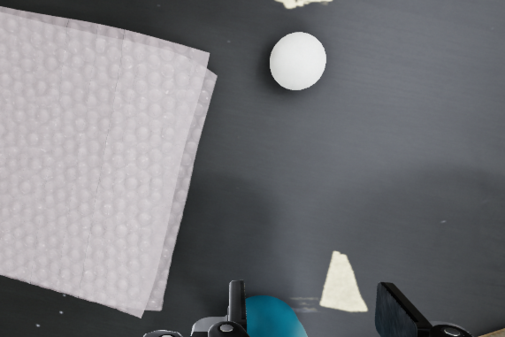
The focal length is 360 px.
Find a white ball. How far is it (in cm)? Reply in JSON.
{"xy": [286, 59], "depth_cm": 23.8}
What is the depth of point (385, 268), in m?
0.296
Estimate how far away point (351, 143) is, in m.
0.280
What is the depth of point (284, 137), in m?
0.283
